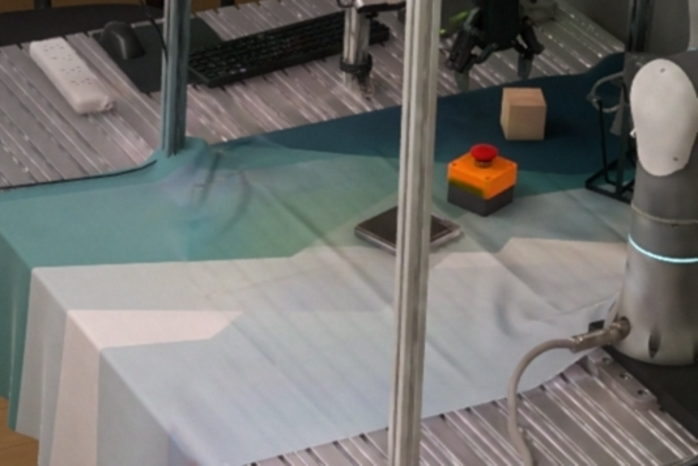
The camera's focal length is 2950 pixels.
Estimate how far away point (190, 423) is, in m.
3.891
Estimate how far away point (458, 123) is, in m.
4.693
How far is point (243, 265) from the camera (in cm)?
426.7
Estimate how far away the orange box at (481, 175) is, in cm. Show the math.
Actual size: about 10.8 cm
Opposite edges: (479, 215), (483, 143)
Size in pixels = sqrt((483 - 479)^2 + (215 - 143)^2) = 72 px
Depth = focal length * actual size / size in pixels = 2950 * 10.8 / 72 = 442.5 cm
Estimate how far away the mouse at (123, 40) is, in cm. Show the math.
Actual size: about 5.3 cm
Opposite edges: (111, 53), (134, 30)
Size in pixels = sqrt((134 - 111)^2 + (53 - 30)^2) = 33 px
Depth = focal length * actual size / size in pixels = 2950 * 5.3 / 33 = 473.8 cm
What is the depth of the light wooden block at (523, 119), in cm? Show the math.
Actual size: about 8.2 cm
Opposite edges: (523, 89), (523, 140)
Size in pixels = 140 - 89 = 51 px
Depth = focal length * actual size / size in pixels = 2950 * 8.2 / 51 = 474.3 cm
